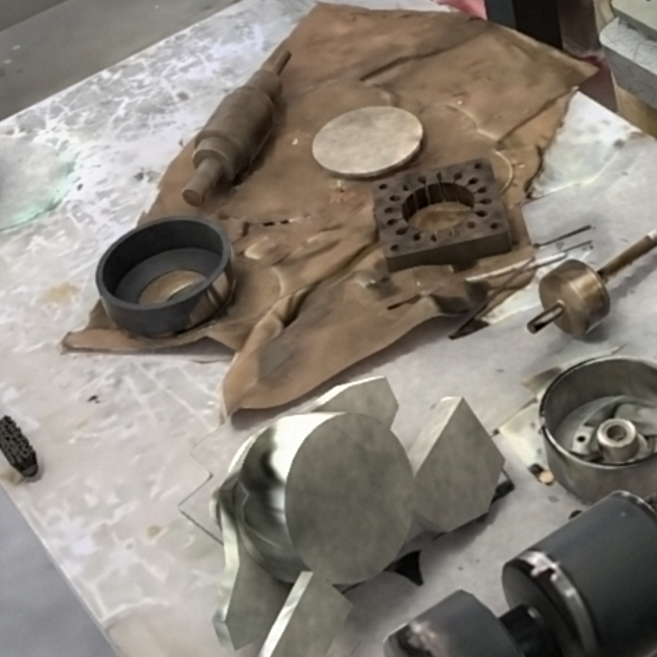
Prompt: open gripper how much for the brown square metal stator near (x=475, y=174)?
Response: 6.8 cm

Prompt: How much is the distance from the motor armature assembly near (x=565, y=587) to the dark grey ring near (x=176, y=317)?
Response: 31.0 cm

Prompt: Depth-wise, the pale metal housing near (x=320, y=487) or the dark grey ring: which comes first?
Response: The pale metal housing

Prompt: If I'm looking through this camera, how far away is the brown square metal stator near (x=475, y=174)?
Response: 96.8 cm

